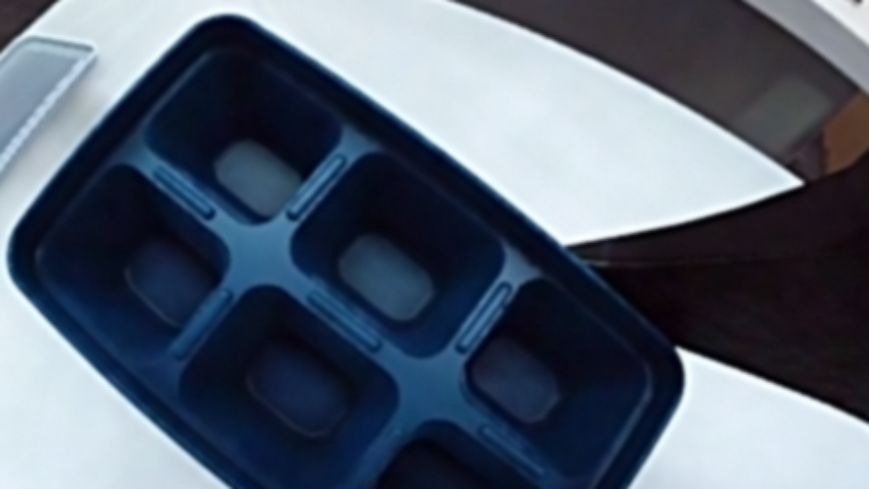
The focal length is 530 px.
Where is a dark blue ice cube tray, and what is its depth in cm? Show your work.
Pixel: (243, 296)
Edges: (223, 482), (472, 171)
Size in the image = √((472 − 223)² + (482 − 171)²) = 398 px
Actual size ≈ 6.3 cm
Depth = focal length × actual size / size in the image = 530 × 6.3 / 398 = 8.4 cm
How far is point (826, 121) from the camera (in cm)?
36.1
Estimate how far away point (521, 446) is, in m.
0.086
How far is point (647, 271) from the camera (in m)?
0.073
